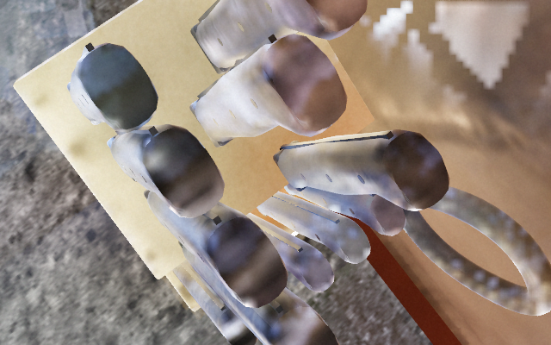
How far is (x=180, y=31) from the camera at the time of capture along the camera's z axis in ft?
0.930

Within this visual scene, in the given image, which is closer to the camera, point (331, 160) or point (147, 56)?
point (331, 160)

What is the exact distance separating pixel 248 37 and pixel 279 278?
7.6 centimetres

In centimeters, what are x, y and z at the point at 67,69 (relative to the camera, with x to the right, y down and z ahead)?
(-7.4, -3.7, 27.2)

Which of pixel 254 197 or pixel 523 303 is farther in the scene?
pixel 254 197

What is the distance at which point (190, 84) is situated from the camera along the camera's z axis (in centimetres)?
28.7

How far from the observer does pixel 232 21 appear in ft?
0.738

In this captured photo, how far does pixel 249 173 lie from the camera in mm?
298

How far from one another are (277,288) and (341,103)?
0.151ft

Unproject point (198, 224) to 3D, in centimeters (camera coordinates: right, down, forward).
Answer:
(-1.9, 1.3, 18.8)

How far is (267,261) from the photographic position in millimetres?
178

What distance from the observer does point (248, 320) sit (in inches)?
7.85

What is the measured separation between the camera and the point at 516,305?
0.755 feet

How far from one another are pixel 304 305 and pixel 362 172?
44 millimetres

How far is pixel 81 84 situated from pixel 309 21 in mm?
54

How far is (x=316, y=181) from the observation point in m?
0.259

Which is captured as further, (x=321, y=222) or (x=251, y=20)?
(x=321, y=222)
